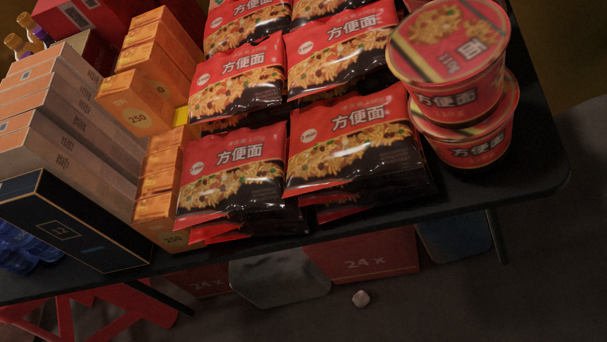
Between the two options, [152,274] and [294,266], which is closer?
[152,274]

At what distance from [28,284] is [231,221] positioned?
18.48 inches

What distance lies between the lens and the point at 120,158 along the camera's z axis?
2.697 feet

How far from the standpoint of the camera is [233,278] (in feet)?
4.71

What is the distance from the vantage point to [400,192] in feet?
2.34

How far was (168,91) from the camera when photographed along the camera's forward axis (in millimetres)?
850

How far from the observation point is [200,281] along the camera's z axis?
5.146 ft

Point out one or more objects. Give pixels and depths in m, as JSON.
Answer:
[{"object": "noodle tub", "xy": [486, 151], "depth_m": 0.654}, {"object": "dark blue gift box", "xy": [78, 234], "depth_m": 0.772}, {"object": "noodle packet", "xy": [229, 91], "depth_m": 0.781}, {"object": "long carton", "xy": [15, 150], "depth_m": 0.672}]

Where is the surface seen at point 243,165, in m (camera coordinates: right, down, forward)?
(-0.086, -0.007, 0.734)

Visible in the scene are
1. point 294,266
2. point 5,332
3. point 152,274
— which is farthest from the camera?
point 5,332

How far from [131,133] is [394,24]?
18.71 inches

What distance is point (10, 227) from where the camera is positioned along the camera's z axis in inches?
33.83

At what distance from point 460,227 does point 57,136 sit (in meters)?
0.94

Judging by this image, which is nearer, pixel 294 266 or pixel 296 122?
pixel 296 122

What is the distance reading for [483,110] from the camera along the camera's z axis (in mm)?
599

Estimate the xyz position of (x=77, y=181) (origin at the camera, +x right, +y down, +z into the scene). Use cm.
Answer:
(-32.6, 1.6, 73.7)

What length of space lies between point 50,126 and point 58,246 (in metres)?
0.20

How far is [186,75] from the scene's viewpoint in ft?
2.90
